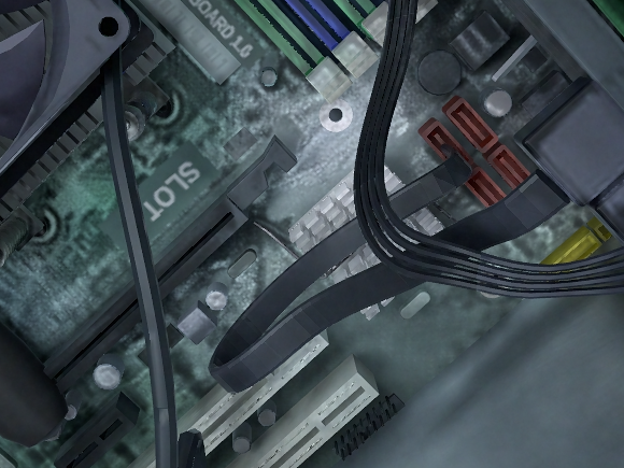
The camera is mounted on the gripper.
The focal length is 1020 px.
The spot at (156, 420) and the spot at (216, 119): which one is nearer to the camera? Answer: The nearer one is the spot at (156, 420).
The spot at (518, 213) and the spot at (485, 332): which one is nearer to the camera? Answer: The nearer one is the spot at (518, 213).
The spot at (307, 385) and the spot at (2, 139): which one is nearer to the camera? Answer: The nearer one is the spot at (2, 139).
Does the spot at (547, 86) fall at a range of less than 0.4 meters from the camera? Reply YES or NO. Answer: YES.
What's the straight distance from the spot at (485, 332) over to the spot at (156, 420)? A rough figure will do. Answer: The distance is about 0.12 meters.
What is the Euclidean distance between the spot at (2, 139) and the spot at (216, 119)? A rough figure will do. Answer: Estimated: 0.06 meters.
